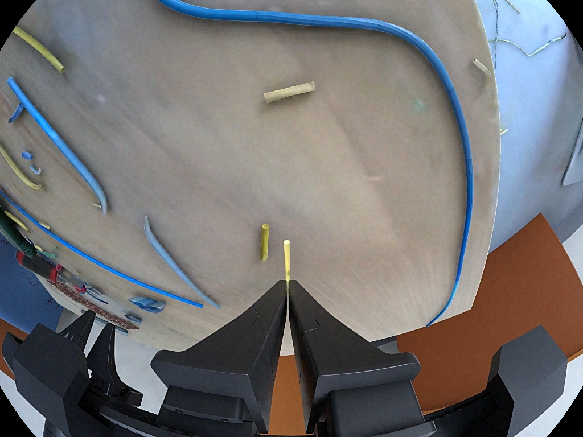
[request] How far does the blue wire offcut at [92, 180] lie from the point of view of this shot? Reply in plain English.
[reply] Roughly 8.8 centimetres from the viewpoint.
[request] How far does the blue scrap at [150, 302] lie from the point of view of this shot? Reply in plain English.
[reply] Roughly 19.6 centimetres from the viewpoint.
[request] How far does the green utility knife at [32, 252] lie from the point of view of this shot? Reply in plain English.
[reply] Roughly 15.6 centimetres from the viewpoint.
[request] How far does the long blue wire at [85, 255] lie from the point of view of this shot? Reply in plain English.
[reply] Roughly 14.6 centimetres from the viewpoint.
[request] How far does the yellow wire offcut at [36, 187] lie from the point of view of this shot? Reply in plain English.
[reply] Roughly 8.7 centimetres from the viewpoint.
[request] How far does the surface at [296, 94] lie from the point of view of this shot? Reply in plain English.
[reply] Roughly 6.7 centimetres from the viewpoint.
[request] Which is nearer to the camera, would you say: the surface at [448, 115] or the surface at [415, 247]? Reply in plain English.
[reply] The surface at [448, 115] is closer.
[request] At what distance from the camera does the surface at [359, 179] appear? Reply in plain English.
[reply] Roughly 9.5 centimetres from the viewpoint.
